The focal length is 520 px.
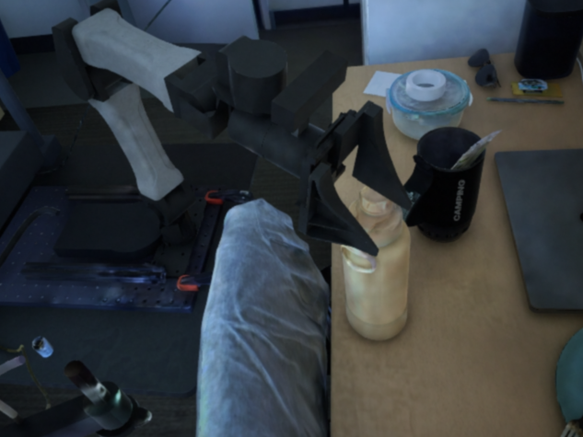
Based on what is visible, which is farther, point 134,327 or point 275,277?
point 134,327

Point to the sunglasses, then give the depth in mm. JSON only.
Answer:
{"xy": [484, 75], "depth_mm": 1184}

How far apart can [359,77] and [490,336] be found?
730 mm

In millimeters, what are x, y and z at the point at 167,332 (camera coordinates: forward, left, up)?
(894, 213, -195)

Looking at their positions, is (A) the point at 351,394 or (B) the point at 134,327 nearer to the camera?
(A) the point at 351,394

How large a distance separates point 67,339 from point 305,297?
1.417 ft

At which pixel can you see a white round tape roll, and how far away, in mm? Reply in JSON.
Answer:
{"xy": [421, 76], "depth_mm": 1072}

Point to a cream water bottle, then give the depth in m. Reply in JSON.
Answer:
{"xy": [381, 305], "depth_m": 0.728}

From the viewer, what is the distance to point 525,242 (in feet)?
2.82

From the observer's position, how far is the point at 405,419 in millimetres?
712

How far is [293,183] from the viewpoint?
218.0cm

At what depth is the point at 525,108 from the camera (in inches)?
43.92

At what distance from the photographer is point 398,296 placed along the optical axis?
28.62 inches

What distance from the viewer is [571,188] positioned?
92.3 centimetres

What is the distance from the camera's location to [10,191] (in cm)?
112.7

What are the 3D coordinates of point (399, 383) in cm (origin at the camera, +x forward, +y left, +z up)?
(74.7, -15.4, -23.6)

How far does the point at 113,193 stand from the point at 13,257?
0.23m

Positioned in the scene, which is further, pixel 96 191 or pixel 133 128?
pixel 96 191

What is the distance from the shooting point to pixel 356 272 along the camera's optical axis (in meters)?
0.69

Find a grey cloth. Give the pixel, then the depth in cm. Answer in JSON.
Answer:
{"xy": [255, 294], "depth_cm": 69.8}

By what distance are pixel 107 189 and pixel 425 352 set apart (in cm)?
73.3
